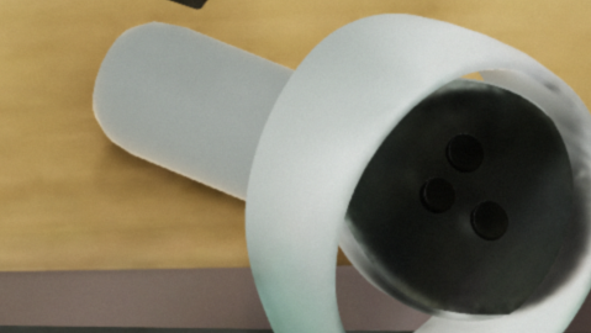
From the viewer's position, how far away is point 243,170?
0.818m

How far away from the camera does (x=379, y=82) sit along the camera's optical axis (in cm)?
77.4

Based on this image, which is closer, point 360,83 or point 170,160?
point 360,83

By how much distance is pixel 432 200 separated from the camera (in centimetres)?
79.3

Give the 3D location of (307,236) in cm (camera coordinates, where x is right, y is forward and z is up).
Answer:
(0.3, 75.9, -1.5)

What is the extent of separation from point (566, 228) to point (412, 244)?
0.038m

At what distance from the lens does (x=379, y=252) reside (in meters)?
0.788

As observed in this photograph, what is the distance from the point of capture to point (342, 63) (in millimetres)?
776

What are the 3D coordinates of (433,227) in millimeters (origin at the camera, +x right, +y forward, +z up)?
(30, 794, -13)

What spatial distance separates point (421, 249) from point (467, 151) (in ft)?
0.084

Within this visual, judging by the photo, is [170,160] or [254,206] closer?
[254,206]

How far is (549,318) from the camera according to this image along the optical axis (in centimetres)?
79.3

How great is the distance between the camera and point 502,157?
80.4 cm

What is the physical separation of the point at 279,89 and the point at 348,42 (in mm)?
42

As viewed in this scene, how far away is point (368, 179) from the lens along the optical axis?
791 mm
